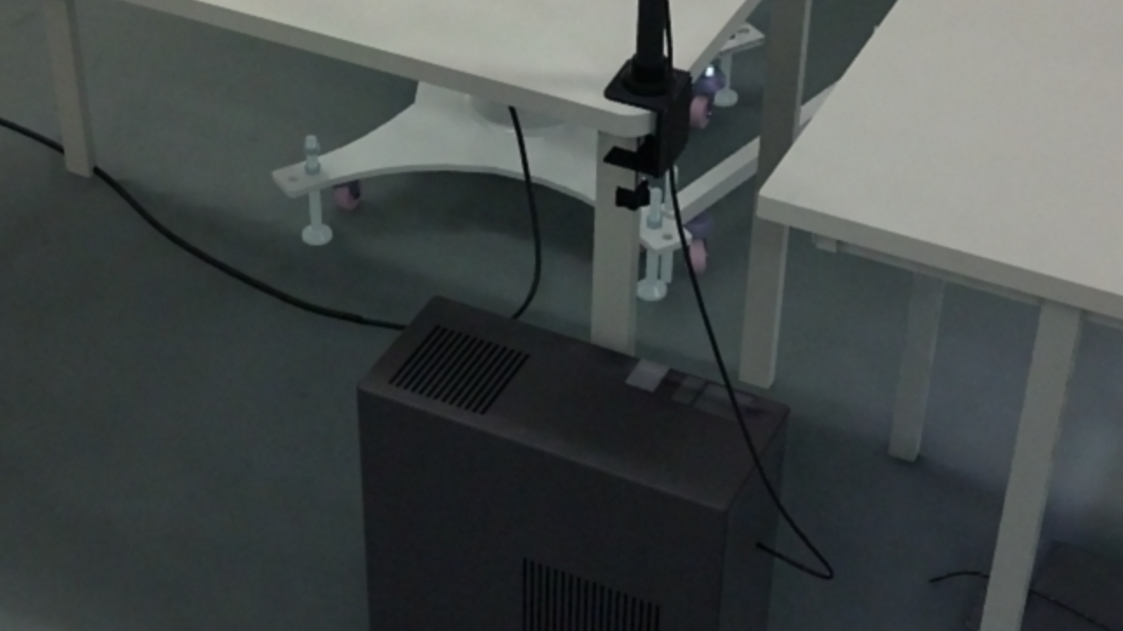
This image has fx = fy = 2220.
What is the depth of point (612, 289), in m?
2.315
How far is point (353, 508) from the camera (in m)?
2.785
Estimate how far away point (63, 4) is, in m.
3.182
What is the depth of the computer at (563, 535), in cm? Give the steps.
Physical size ≈ 46.5 cm
Endpoints: (360, 469), (769, 602)
Size in pixels = √((769 − 360)² + (602 − 469)²) = 430 px
Distance from the camera = focal length × physical size / size in pixels = 2220 × 46.5 / 430 = 240.1 cm
